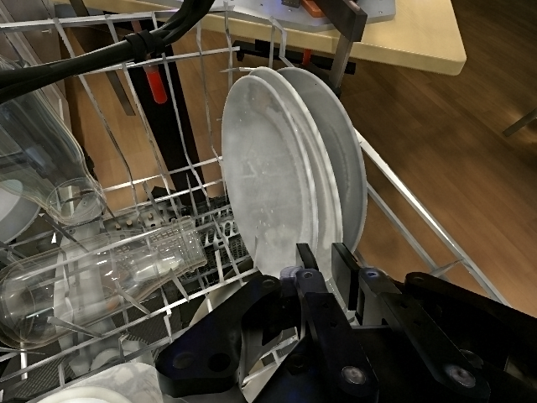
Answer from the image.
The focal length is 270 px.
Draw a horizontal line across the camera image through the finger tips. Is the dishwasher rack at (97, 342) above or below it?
In the camera image, the dishwasher rack at (97, 342) is below the finger tips.
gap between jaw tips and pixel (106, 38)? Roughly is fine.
About 45 centimeters straight-line.
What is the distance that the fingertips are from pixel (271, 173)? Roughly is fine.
approx 11 centimeters
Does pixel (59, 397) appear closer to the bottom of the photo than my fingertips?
Yes.
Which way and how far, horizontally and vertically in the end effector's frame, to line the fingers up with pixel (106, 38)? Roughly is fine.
It's 26 centimeters left and 21 centimeters up in the gripper's frame.
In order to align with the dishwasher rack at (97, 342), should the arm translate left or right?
Hmm, left.
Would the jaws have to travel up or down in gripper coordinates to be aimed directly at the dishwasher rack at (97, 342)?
Go down.
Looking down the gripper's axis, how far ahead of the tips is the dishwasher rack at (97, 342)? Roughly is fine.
Around 9 centimeters to go.
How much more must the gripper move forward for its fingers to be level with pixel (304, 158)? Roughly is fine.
Pixel (304, 158) is 2 centimeters ahead.
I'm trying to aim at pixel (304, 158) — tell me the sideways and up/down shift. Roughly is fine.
I'd say 1 centimeter left and 6 centimeters up.
